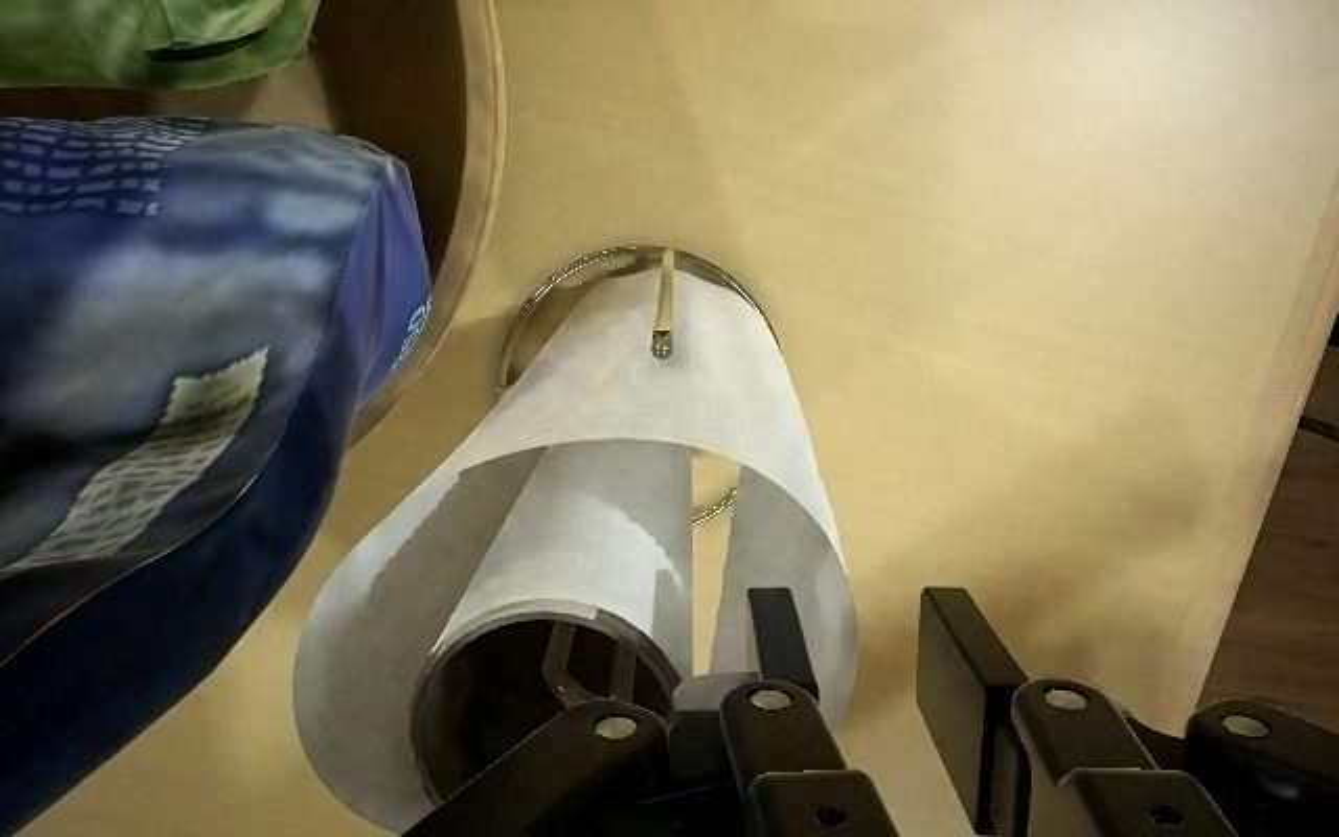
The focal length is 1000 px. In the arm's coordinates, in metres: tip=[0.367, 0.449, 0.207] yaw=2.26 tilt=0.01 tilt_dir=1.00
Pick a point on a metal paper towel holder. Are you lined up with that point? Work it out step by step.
Metal paper towel holder: pixel (666, 312)
Going straight down, the gripper lands at: (746, 361)
Gap right in the image ≈ -0.032 m
Gap up in the image ≈ 0.045 m
Image right, in the arm's axes = (cos(yaw), sin(yaw)) = (cos(2.26), sin(2.26)) = (-0.636, 0.772)
Image up, in the arm's axes = (-sin(yaw), cos(yaw)) = (-0.772, -0.636)
Move = gap right × image right + gap up × image up = -0.032 × (-0.636, 0.772) + 0.045 × (-0.772, -0.636) = (-0.014, -0.053) m
New position = tip + move = (0.367, 0.449) + (-0.014, -0.053) = (0.353, 0.396) m
Length of the move = √((-0.014)² + (-0.053)²) = 0.055 m
Lined up (within 0.02 m)? 0.055 ≥ 0.02, so no
